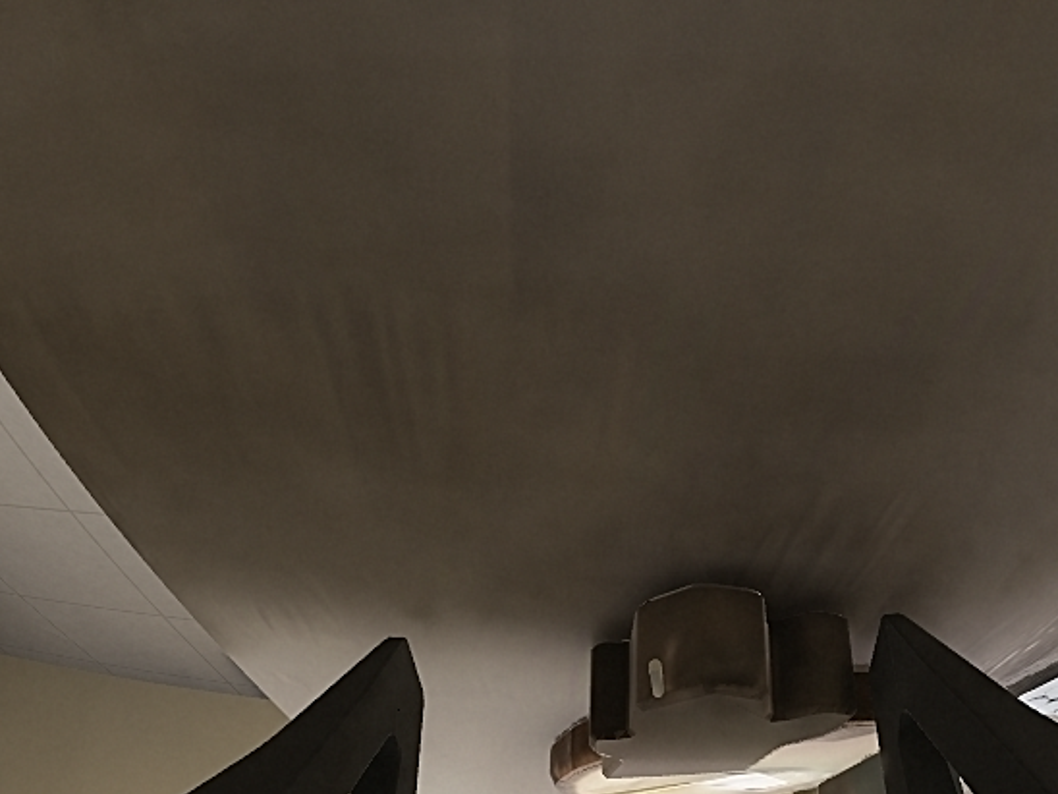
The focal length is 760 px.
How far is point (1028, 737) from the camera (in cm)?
6.6
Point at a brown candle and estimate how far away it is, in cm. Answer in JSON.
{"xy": [645, 688], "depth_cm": 10.0}
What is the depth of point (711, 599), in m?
0.101
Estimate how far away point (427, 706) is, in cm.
16.0
